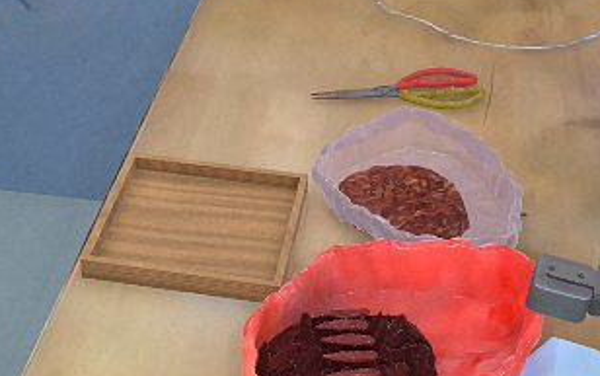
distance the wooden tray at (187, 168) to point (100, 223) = 15 cm.
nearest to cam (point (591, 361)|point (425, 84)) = Point (591, 361).
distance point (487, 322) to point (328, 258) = 17 cm.
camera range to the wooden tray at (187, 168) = 134 cm.
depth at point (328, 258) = 117 cm.
